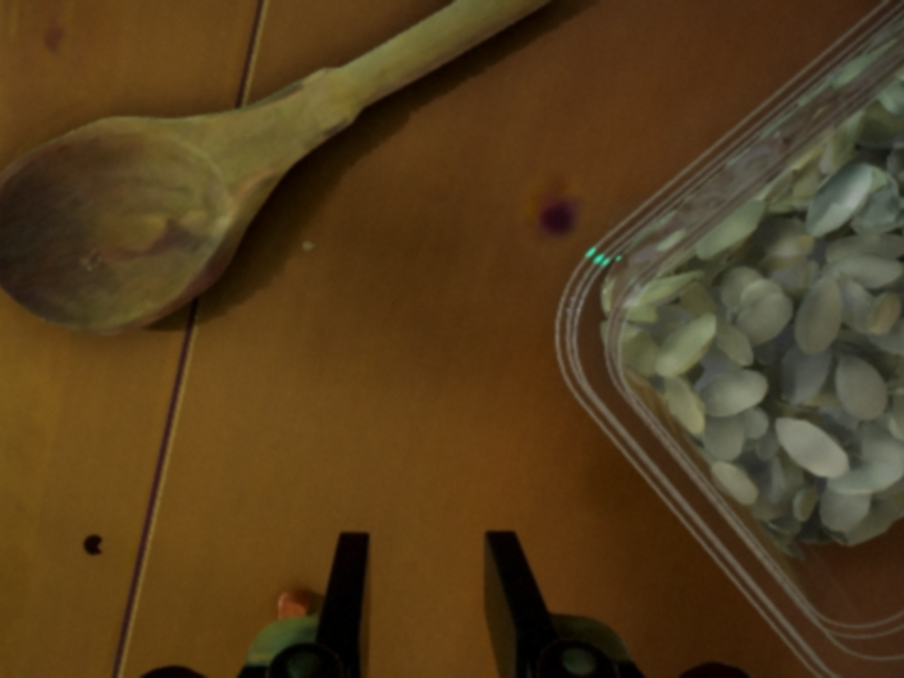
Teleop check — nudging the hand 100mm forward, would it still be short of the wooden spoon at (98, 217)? Nope.
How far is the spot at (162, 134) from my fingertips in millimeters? 132mm.
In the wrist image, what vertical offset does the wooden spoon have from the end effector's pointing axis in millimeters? 79mm up.
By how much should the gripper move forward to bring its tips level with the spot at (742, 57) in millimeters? 68mm.
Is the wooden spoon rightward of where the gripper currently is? Nope.
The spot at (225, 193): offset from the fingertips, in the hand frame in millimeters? 56mm to the left; 85mm up; 50mm forward.
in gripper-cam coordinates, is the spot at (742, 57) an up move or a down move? Up.
